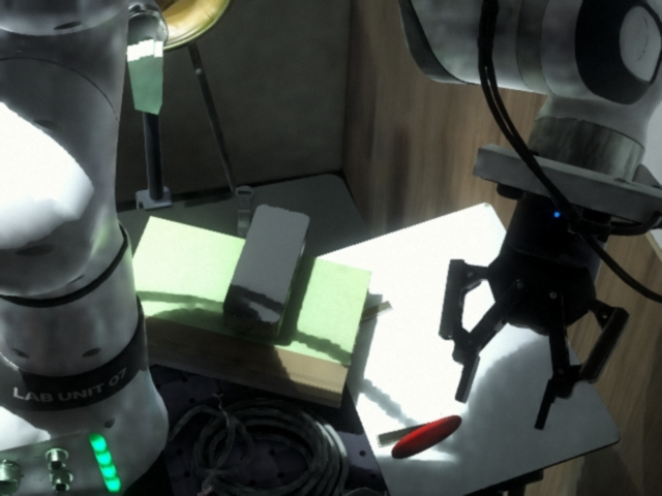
> camera to the spot at 82,494 distance pls
In m, please. Return JSON.
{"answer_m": 1.004}
> How far from the camera would you say the spot at 622,321 is, in m? Return JSON.
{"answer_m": 0.927}
> Please estimate how far the spot at 44,222 lies from the spot at 82,494. In m, please. Return JSON.
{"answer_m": 0.353}
